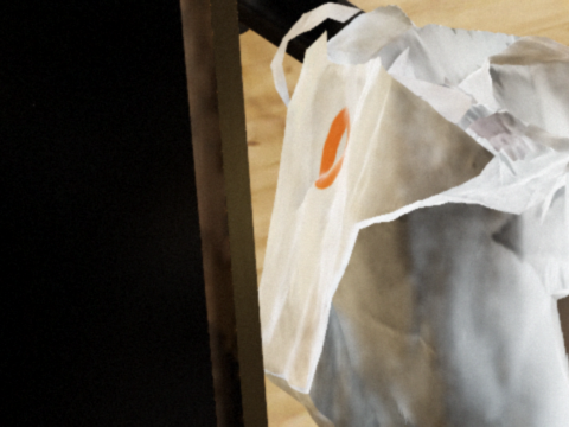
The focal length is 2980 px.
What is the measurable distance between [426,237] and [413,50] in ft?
0.852

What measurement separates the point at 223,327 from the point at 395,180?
0.181 m

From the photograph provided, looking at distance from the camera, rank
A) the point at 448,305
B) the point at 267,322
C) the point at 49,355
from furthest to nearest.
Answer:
the point at 267,322 > the point at 448,305 > the point at 49,355

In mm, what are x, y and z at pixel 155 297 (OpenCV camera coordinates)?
(-92, 60, 2136)

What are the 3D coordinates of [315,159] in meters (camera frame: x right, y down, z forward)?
(0.025, -0.044, 2.415)

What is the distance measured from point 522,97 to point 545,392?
9.38 inches

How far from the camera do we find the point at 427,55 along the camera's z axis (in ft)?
8.051

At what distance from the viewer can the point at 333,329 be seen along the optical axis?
2315 millimetres

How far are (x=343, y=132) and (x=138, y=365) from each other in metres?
0.326

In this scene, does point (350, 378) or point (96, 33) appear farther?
point (350, 378)

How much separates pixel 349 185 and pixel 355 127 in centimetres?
4.8

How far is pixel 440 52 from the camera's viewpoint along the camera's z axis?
2.459 metres

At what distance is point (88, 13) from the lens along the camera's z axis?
78.11 inches

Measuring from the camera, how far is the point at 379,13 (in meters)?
2.480

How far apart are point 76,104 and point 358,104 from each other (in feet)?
1.112

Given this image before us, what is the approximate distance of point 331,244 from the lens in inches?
91.03

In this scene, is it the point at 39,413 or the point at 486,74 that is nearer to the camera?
the point at 39,413

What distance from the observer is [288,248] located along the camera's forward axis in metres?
2.425

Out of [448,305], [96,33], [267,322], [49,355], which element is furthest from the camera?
[267,322]

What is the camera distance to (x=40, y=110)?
6.595 ft

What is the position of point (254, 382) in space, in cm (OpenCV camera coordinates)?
(-2.2, 12.1, 213.9)

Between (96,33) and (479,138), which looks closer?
(96,33)

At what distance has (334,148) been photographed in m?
2.399
